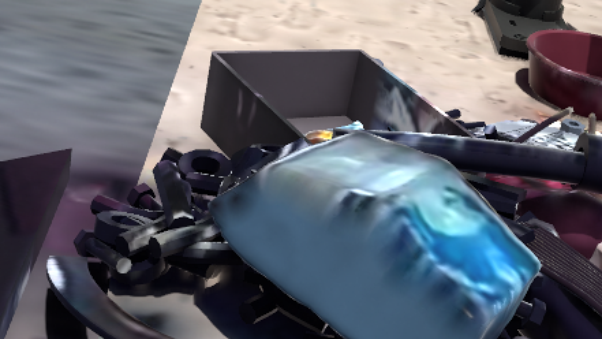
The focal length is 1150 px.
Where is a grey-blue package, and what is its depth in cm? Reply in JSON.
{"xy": [422, 315], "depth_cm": 45.8}
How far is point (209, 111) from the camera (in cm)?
72.7
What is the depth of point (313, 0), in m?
1.03
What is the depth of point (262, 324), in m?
0.56
